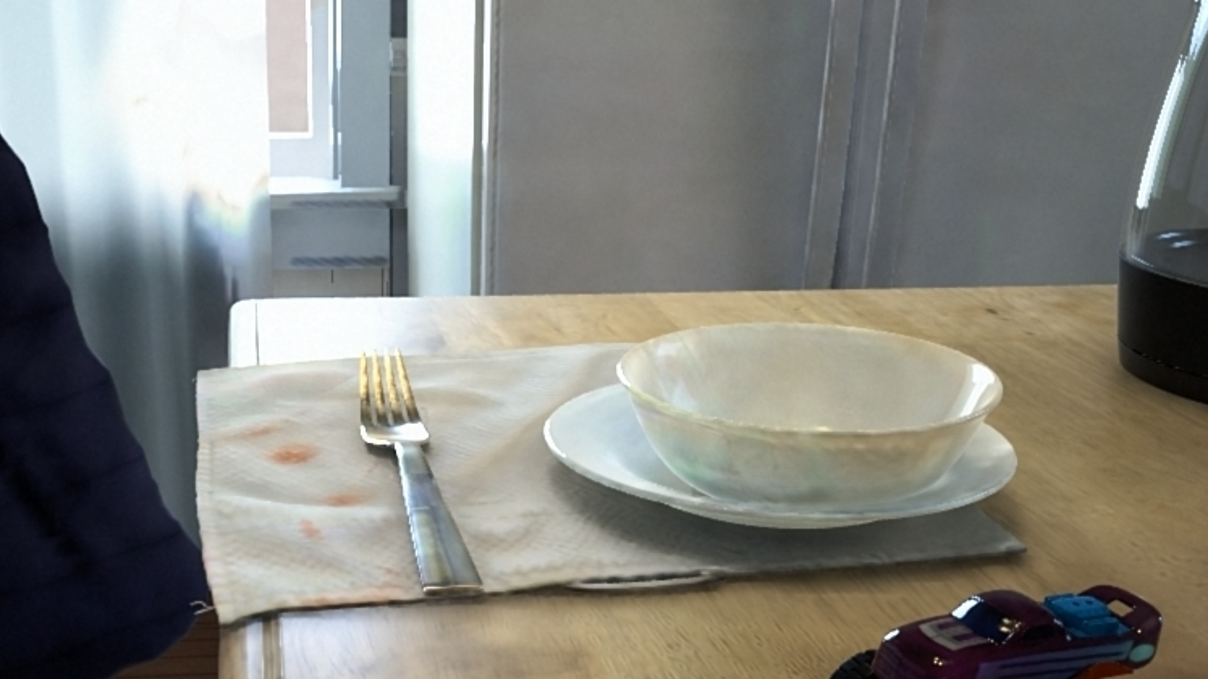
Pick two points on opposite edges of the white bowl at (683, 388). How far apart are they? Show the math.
Actual size ≈ 11.7 cm
Opposite edges: (635, 415), (986, 415)
Apparent size = 986 − 635 = 351 px
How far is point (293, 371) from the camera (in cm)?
71.8
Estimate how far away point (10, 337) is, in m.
1.219
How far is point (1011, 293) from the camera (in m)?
0.893
